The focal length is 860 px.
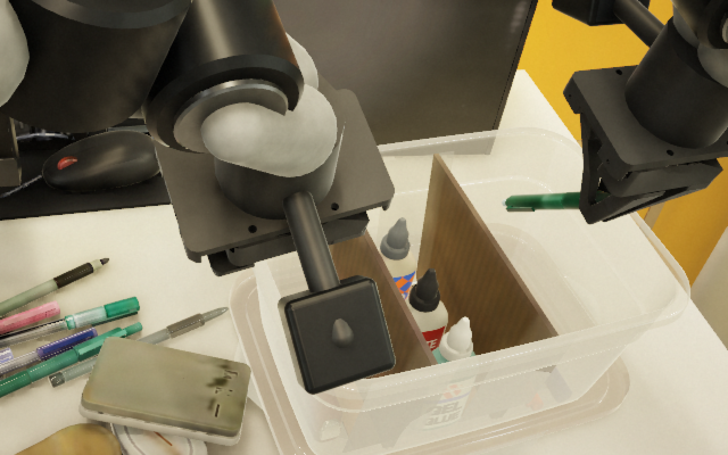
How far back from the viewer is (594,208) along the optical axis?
1.727ft

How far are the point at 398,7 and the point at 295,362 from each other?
1.361 feet

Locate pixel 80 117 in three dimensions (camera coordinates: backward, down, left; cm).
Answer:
(-26.5, -3.4, 8.7)

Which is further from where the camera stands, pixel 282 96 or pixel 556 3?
pixel 556 3

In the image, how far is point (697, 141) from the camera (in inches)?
17.57

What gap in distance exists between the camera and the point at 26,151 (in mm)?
754

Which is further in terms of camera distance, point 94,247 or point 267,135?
point 94,247

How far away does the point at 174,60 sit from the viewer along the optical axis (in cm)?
28.3

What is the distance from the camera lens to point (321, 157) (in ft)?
1.149

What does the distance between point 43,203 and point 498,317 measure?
388 millimetres

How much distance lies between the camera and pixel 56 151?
760 millimetres

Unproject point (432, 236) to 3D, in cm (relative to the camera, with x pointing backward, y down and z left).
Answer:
(-65.7, 0.7, -5.2)

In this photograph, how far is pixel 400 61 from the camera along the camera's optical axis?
0.746 m

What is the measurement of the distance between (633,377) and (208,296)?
0.337 metres

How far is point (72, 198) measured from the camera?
0.721 meters

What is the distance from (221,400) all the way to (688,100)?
345 millimetres

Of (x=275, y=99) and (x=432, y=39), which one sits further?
(x=432, y=39)
